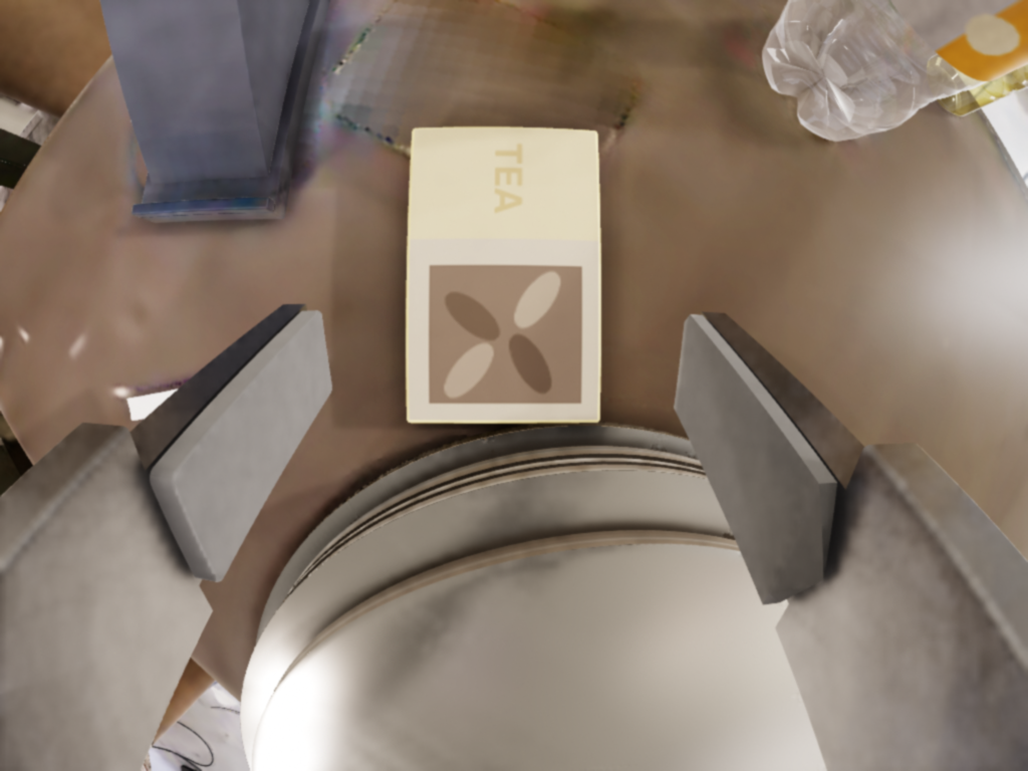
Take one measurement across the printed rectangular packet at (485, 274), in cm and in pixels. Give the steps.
Real size: about 5.7 cm
Edges: (406, 274), (601, 274)
Apparent size = 601 - 406 = 195 px
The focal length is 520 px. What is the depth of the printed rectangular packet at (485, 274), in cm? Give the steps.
Depth = focal length * real size / apparent size = 520 * 5.7 / 195 = 15.2 cm
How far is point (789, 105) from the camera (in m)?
0.168
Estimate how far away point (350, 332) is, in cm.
16.8
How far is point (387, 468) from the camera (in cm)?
17.2
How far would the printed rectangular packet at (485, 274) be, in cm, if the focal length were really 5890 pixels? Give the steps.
Depth = focal length * real size / apparent size = 5890 * 5.7 / 195 = 172.2 cm
